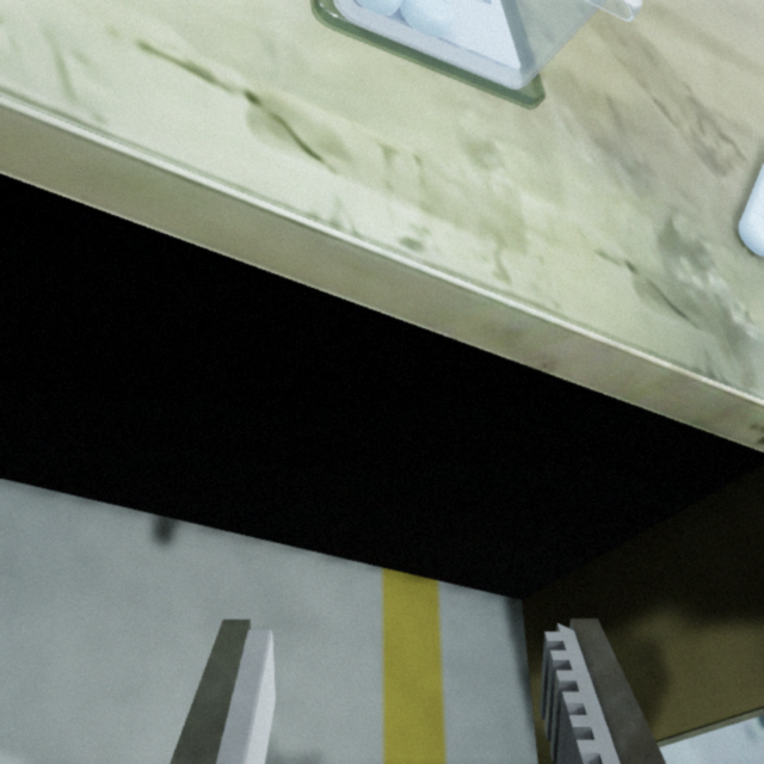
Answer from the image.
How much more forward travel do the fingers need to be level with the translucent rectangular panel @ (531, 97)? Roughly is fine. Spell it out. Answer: Thirty-one centimetres
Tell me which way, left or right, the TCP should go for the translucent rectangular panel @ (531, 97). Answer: Right
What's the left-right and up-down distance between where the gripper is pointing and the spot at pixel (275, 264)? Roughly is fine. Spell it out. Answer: Left by four centimetres and up by one centimetre
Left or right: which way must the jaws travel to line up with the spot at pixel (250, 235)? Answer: Left
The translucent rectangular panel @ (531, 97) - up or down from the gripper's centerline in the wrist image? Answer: Up
